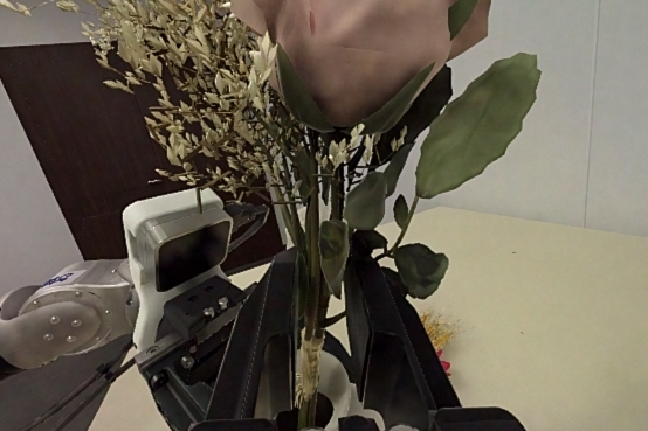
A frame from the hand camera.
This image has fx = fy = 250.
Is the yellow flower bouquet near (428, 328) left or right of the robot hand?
Right
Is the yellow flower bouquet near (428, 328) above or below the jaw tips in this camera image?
Below
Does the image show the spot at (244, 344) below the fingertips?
Yes
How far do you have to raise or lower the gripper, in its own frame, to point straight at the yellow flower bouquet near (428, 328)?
Down by 6.9 in
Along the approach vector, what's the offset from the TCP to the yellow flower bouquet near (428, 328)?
4.1 in
